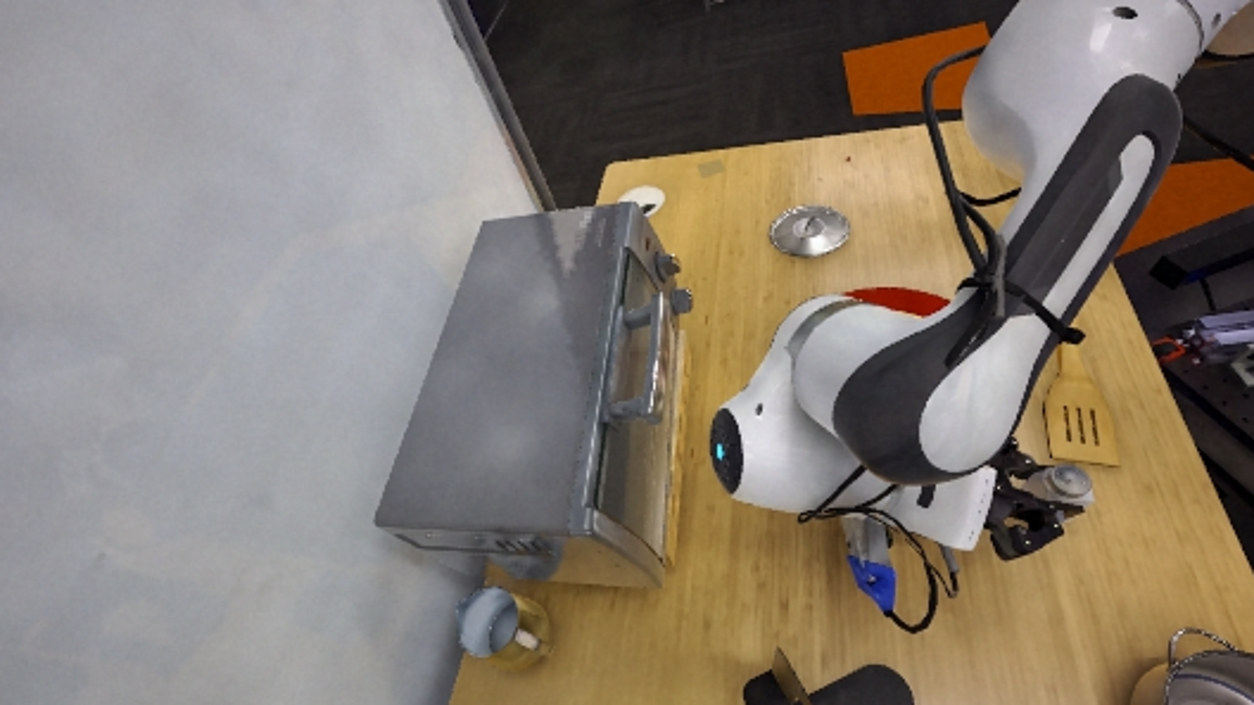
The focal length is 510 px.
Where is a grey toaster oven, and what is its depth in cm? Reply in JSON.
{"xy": [564, 445], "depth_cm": 42.8}
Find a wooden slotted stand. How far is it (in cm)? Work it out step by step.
Position in the image: (678, 399)
Edge pixels: (672, 567), (685, 330)
Apparent size = √((685 − 672)² + (567 − 330)²) = 237 px
Physical size ≈ 30.3 cm
Depth = focal length × physical size ÷ apparent size = 510 × 30.3 ÷ 237 = 65.2 cm
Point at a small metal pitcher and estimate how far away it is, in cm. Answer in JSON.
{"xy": [507, 625], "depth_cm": 60.1}
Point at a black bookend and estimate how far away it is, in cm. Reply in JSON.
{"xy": [865, 703], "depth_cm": 48.0}
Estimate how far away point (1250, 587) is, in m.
0.460
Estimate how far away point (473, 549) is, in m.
0.471
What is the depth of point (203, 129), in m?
0.382
